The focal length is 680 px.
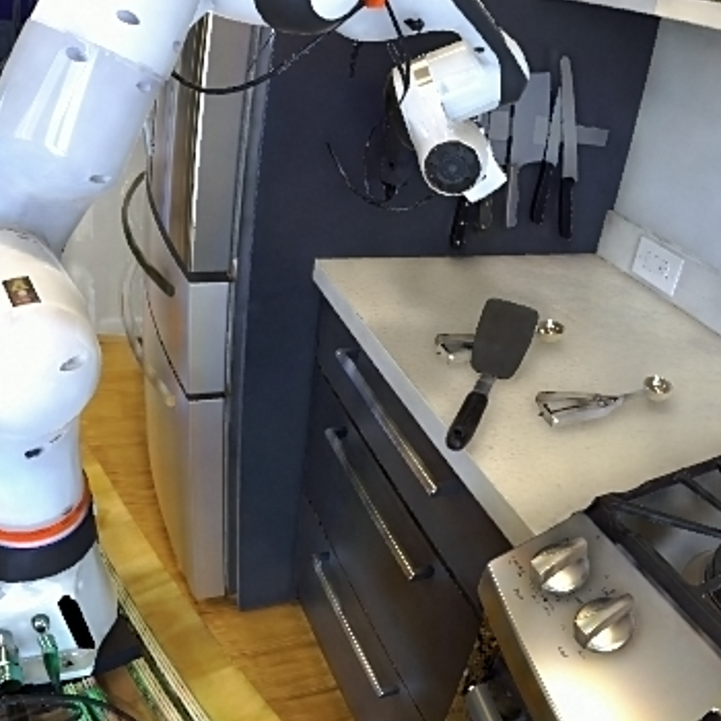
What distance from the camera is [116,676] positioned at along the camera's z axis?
0.616 m

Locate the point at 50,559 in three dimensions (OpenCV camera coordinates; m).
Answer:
(-0.260, 0.170, 0.513)

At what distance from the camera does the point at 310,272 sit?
3.778 feet

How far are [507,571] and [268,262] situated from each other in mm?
700

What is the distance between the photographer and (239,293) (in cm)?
115.5

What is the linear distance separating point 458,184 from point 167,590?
0.587m

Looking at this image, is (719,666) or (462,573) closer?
(719,666)

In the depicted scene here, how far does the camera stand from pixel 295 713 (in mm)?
1327

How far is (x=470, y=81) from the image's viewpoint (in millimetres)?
745

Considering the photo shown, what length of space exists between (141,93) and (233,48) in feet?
1.992

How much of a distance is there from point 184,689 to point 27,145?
49.0 centimetres

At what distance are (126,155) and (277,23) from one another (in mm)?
140

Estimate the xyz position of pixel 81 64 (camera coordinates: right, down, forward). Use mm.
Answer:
(-175, -175, 363)

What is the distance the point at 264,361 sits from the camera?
121.3 centimetres

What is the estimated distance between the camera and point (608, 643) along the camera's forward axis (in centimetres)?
48.5

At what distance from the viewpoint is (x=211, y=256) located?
43.18 inches

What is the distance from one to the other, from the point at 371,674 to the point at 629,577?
645mm

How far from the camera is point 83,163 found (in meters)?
0.394

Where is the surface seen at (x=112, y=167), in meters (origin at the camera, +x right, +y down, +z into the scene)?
(-0.167, -0.123, 0.416)
